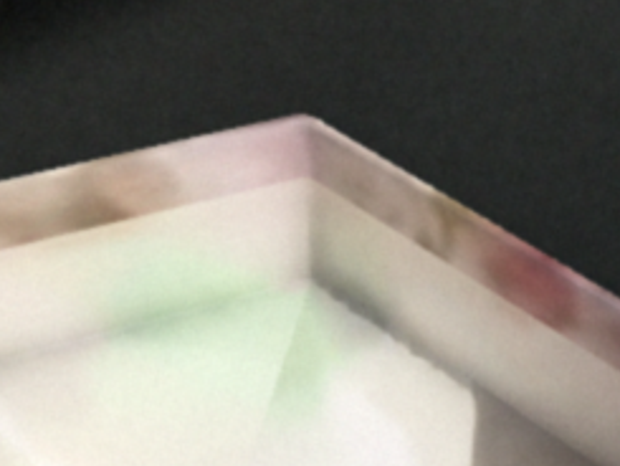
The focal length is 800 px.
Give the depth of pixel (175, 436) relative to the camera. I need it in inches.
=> 5.9 inches
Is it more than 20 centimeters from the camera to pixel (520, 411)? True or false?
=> False
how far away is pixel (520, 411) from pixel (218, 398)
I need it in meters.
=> 0.058 meters
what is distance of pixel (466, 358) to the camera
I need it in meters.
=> 0.148 meters
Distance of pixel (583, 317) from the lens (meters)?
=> 0.116 meters
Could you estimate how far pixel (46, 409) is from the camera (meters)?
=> 0.156 meters
